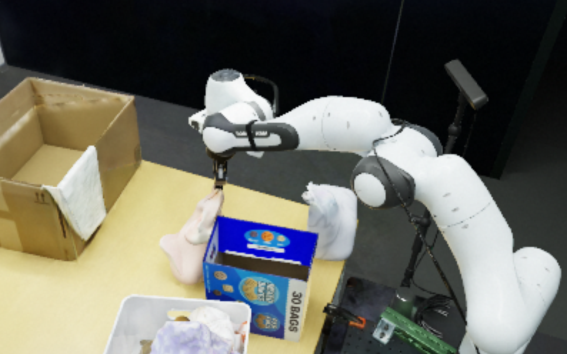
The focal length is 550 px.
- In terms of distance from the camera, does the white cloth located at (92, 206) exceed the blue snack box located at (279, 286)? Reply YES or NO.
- YES
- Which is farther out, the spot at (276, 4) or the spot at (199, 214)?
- The spot at (276, 4)
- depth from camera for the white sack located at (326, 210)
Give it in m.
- 1.49 meters
